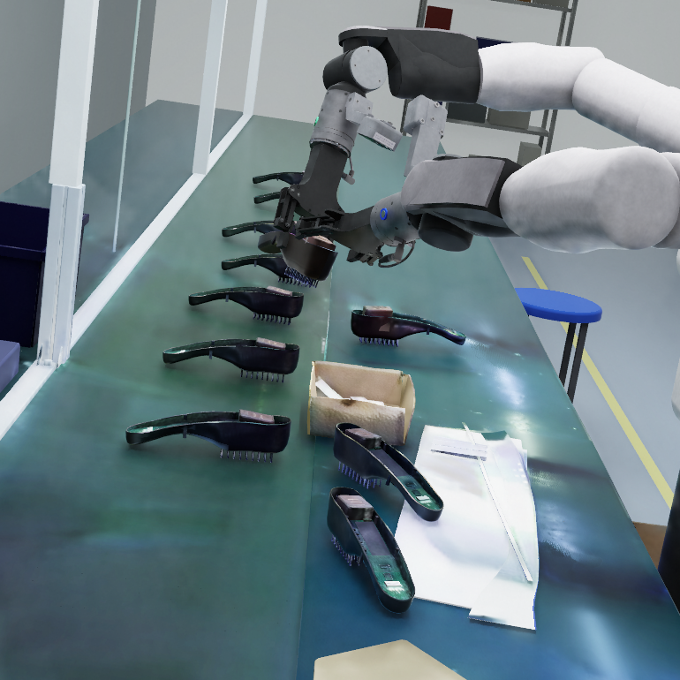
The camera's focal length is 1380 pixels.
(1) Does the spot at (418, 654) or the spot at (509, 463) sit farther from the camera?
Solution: The spot at (509, 463).
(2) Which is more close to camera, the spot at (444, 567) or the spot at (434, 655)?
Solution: The spot at (434, 655).
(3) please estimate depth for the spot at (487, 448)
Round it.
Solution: 1.9 meters.
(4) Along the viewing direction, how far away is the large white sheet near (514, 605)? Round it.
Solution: 1.4 meters.
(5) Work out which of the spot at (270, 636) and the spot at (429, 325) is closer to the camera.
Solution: The spot at (270, 636).
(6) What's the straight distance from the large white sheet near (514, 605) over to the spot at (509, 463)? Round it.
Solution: 0.4 meters.
